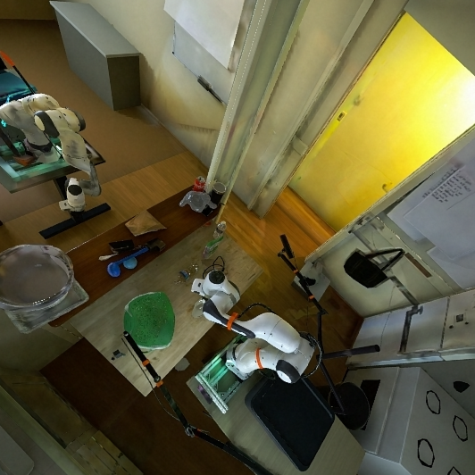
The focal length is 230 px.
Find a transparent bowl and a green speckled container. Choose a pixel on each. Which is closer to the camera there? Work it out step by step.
Transparent bowl: pixel (4, 281), depth: about 92.0 cm
Green speckled container: pixel (132, 320), depth: about 109.3 cm
Compare the depths: 92.0 < 109.3
Answer: transparent bowl
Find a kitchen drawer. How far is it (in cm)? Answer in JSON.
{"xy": [89, 444], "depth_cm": 134.3}
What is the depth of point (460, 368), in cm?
177.6
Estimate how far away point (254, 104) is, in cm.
125.8
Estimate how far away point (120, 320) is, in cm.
127.1
